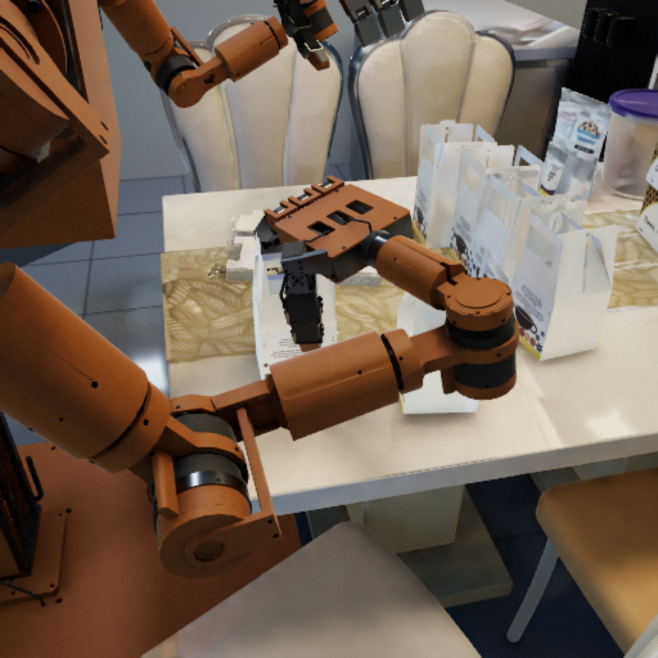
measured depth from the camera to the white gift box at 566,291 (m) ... 0.92
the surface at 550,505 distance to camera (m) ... 1.09
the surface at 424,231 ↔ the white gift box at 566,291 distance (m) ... 0.39
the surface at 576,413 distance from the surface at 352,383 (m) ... 0.44
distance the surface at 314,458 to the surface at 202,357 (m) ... 0.26
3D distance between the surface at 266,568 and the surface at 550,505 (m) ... 0.49
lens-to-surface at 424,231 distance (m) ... 1.26
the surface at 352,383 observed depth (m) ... 0.59
